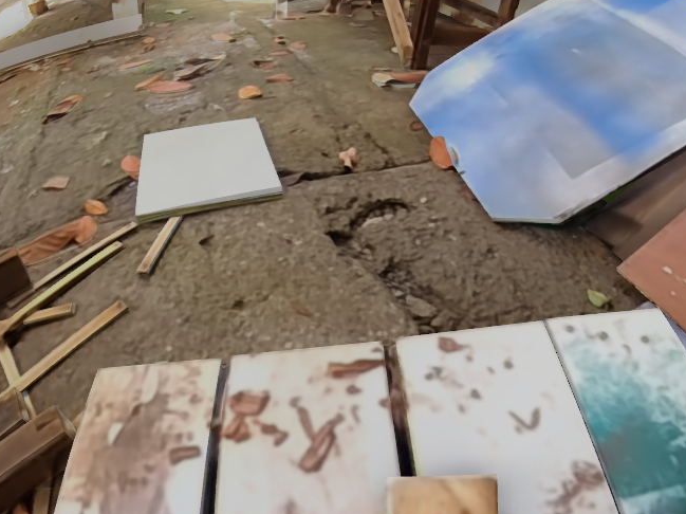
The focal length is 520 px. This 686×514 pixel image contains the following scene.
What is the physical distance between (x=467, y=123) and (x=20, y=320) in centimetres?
97.0

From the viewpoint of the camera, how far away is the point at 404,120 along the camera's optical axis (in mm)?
1266

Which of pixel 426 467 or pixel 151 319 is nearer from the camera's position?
pixel 426 467

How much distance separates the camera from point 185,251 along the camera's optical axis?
84.6cm

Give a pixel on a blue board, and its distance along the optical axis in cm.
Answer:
[515,139], 100.4 cm

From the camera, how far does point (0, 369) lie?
2.136 ft

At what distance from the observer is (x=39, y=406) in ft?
1.979

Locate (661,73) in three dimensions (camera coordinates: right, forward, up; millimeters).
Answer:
(624, 876, 408)

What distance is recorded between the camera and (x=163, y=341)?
69.2 cm

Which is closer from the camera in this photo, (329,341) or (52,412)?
(52,412)

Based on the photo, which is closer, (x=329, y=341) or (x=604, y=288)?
(x=329, y=341)

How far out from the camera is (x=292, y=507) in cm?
19.6

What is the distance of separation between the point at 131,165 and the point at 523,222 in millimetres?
845

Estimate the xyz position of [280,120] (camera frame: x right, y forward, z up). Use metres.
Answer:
(-0.163, 1.272, 0.344)

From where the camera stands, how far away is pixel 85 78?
65.00 inches

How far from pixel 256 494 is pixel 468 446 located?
96 mm

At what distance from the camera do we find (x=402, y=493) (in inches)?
6.85

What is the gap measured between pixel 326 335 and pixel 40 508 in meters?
0.439
